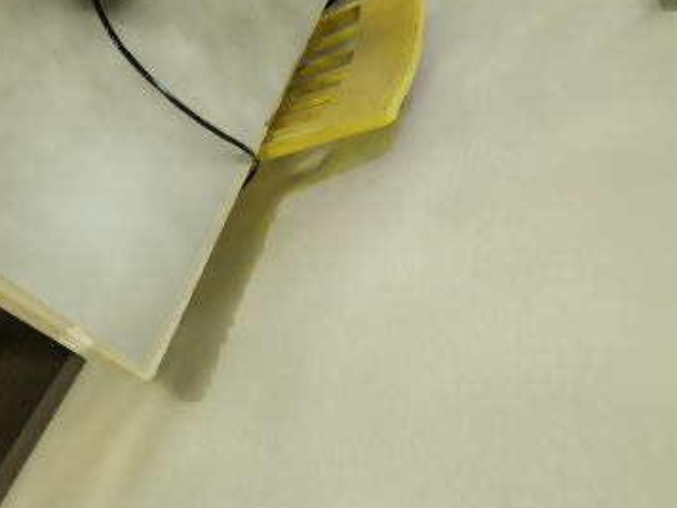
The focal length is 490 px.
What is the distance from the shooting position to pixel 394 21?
0.788 metres

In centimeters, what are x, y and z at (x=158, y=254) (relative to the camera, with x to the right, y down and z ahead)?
(-17.9, -0.2, 43.8)

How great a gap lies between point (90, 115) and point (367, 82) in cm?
39.0

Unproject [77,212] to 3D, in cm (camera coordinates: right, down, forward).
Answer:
(-23.2, -3.8, 38.4)

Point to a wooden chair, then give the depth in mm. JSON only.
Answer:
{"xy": [390, 46], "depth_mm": 743}

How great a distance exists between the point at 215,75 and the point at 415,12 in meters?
0.370

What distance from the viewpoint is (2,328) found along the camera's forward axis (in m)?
0.937

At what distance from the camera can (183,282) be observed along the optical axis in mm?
451

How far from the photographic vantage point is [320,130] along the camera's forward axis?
2.024ft

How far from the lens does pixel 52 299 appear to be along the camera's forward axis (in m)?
0.349

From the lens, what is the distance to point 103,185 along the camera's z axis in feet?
1.347

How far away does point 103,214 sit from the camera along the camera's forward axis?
0.403 metres

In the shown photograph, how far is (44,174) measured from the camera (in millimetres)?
369
